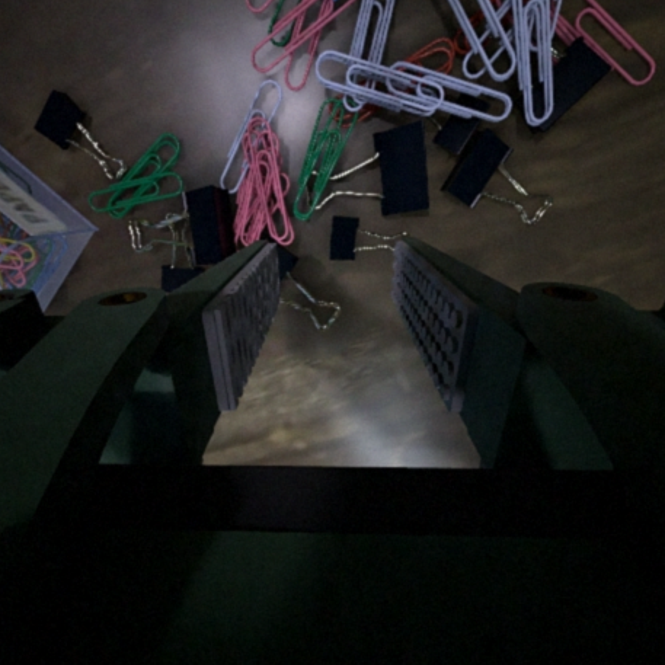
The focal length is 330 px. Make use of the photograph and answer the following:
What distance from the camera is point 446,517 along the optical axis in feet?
0.07

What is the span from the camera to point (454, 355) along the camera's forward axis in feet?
0.20

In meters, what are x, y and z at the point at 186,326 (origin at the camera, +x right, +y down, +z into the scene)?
(-0.023, -0.001, 0.050)

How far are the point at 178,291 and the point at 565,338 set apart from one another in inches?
2.39

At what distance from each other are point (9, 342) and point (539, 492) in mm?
60

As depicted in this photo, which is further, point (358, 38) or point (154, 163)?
point (154, 163)

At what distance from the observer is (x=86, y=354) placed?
3.0cm

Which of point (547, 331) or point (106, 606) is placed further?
point (547, 331)

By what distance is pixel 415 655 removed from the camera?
0.048 ft

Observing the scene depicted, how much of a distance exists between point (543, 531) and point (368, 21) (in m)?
0.16

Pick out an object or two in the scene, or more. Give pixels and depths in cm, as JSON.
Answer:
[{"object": "white paper clip", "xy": [549, 54], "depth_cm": 11.7}, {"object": "binder clip", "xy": [338, 236], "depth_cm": 15.0}]

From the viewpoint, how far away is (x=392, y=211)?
0.14 m

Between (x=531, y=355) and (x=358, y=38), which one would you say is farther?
(x=358, y=38)

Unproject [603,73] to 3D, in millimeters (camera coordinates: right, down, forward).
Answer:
(94, -90, 120)

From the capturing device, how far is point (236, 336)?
68 mm

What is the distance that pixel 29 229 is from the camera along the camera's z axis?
0.13m

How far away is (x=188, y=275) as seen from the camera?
16.2 centimetres
